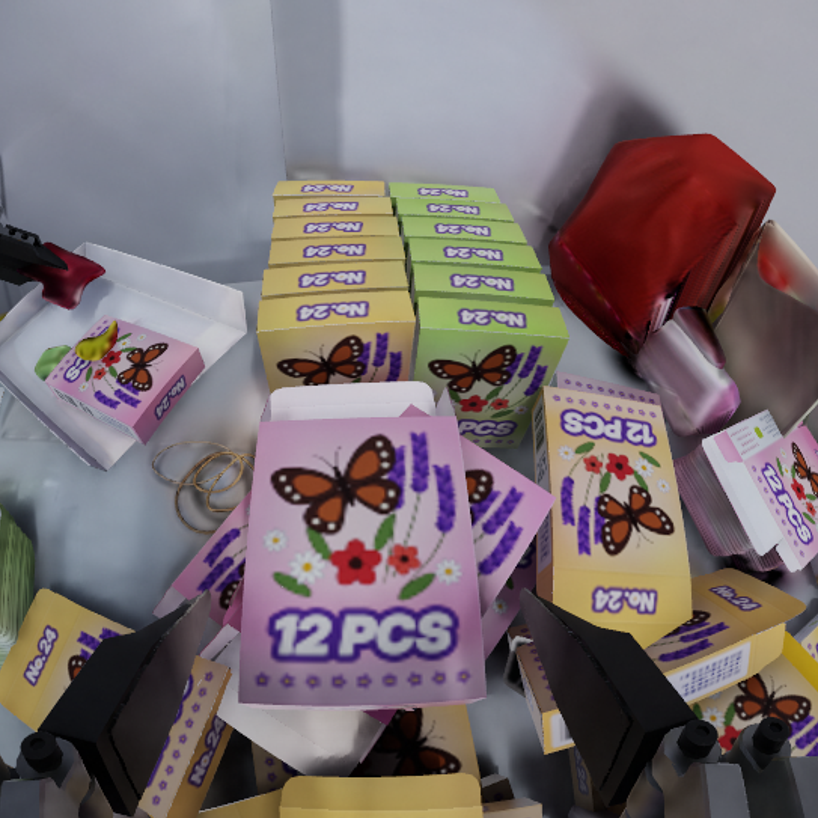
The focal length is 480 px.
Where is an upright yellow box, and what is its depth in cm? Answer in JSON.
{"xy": [308, 208], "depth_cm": 24.2}
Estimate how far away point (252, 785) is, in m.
0.17
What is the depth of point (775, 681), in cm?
12.3
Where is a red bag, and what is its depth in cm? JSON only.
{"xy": [621, 271], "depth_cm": 25.8}
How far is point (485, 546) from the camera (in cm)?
15.3
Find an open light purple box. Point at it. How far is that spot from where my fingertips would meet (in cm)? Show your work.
Where the fingertips would meet: at (366, 596), depth: about 11.7 cm
Open light purple box: at (393, 538), depth: about 13.4 cm
Forward = object depth - fingertip depth = 13.4 - 11.7 = 1.7 cm
Right of the fingertips: about 0.8 cm
Down from the fingertips: about -1.2 cm
Straight-line distance = sqrt(forward^2 + right^2 + down^2) = sqrt(1.7^2 + 0.8^2 + (-1.2)^2) = 2.2 cm
